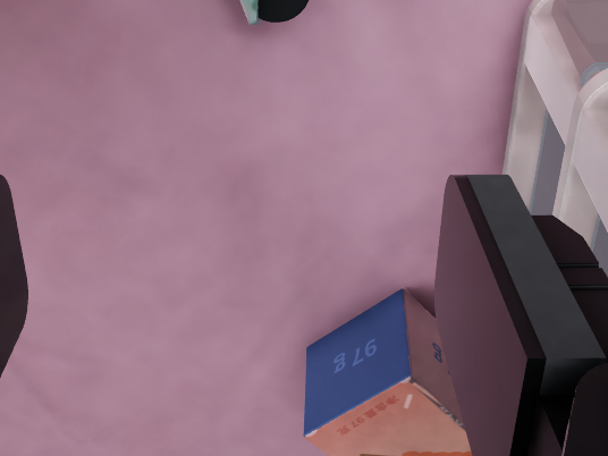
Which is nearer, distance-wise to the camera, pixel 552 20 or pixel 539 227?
pixel 539 227

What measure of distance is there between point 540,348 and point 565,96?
0.178 m

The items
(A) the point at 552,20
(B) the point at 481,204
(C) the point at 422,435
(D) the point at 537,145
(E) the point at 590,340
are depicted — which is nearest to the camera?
(E) the point at 590,340

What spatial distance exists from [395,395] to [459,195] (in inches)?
8.93

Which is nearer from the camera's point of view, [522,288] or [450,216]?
[522,288]

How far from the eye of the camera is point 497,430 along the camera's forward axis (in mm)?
81

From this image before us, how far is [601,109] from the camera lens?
8.63 inches

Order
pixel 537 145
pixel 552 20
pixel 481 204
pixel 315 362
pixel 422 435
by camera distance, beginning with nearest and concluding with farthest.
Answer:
1. pixel 481 204
2. pixel 552 20
3. pixel 537 145
4. pixel 422 435
5. pixel 315 362

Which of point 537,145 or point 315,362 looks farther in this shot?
point 315,362

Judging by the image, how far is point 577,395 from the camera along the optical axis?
0.216 feet

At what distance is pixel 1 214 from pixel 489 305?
58 mm

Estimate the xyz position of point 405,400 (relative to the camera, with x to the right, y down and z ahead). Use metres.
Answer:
(0.038, 0.064, 0.315)

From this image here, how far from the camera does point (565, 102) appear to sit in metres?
0.236

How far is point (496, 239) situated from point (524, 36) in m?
0.207

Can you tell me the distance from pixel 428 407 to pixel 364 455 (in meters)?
0.036

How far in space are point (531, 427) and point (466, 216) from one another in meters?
0.026

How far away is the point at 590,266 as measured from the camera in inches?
3.60

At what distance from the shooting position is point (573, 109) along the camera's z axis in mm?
228

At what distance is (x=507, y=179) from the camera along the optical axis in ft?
0.326

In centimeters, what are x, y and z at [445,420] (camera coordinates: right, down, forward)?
(5.3, 7.2, 32.1)

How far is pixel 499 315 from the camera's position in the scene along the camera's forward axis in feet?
0.262

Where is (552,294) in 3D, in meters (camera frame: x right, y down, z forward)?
(0.023, 0.006, 0.079)

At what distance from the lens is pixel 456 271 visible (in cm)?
9.9
